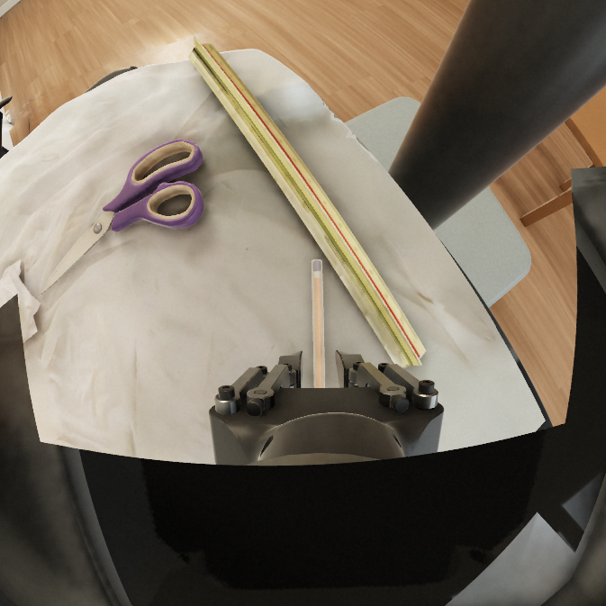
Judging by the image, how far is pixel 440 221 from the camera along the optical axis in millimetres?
503

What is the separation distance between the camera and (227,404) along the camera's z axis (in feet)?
0.40

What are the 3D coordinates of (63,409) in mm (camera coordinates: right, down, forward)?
(-215, 97, 248)

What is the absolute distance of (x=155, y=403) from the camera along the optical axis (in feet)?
0.81

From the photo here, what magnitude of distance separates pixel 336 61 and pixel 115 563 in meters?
1.37

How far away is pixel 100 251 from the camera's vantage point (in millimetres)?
258

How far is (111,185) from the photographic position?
262 millimetres

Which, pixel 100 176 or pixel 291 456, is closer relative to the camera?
pixel 291 456

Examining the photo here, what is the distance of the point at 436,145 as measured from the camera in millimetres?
318

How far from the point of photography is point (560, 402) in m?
0.94

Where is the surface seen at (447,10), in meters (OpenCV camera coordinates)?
(0.662, -1.333, 1.073)

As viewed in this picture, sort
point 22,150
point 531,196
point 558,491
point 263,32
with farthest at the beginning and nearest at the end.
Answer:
point 263,32
point 531,196
point 22,150
point 558,491

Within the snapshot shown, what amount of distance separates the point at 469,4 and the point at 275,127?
19.0 centimetres

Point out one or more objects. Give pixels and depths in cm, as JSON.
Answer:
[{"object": "yellow triangular ruler", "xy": [320, 225], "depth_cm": 23.8}, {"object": "purple handled scissors", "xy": [131, 197], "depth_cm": 24.6}, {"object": "orange pencil", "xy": [320, 330], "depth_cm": 24.2}]

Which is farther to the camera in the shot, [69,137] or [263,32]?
[263,32]

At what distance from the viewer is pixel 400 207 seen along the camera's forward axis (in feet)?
0.84

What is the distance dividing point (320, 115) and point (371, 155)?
0.06m

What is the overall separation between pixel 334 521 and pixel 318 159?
274mm
